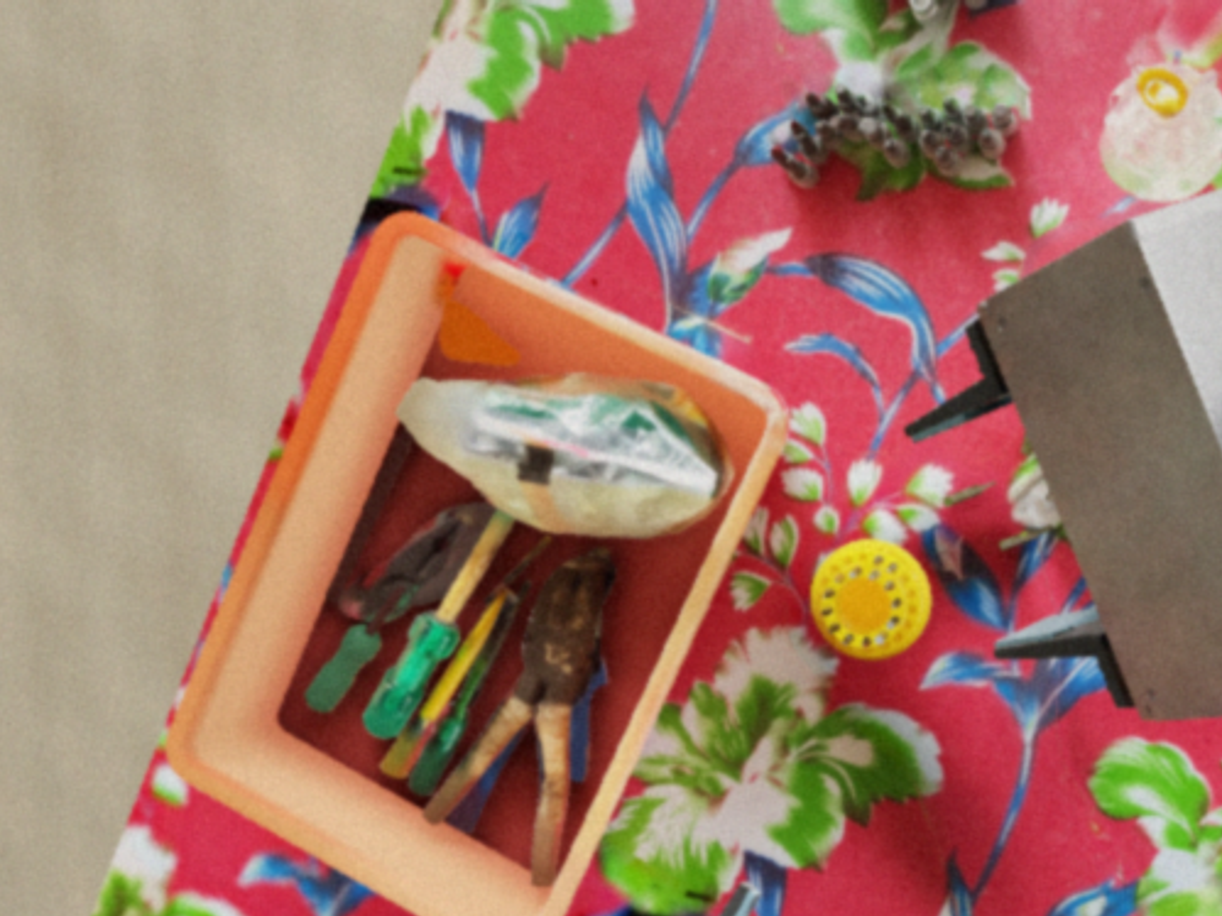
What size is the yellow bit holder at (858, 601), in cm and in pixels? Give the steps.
Physical size ≈ 5.5 cm
Edges: (828, 556), (913, 641)
Size in pixels = √((913 - 828)² + (641 - 556)²) = 120 px
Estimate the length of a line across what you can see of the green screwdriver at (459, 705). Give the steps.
Physical size ≈ 11.2 cm
Edges: (416, 793), (515, 595)
Size in pixels = √((515 - 416)² + (793 - 595)²) = 221 px
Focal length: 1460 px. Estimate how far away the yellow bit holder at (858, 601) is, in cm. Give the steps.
Distance from the camera = focal length × physical size / size in pixels = 1460 × 5.5 / 120 = 66.9 cm
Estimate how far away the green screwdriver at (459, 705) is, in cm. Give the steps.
Distance from the camera = focal length × physical size / size in pixels = 1460 × 11.2 / 221 = 74.0 cm
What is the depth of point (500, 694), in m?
0.72
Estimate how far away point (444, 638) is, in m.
0.70
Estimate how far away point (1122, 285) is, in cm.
42.9
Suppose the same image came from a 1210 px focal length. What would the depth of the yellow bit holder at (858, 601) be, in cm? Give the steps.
Distance from the camera = focal length × physical size / size in pixels = 1210 × 5.5 / 120 = 55.5 cm
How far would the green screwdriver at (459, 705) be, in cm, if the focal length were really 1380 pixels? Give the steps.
Distance from the camera = focal length × physical size / size in pixels = 1380 × 11.2 / 221 = 69.9 cm
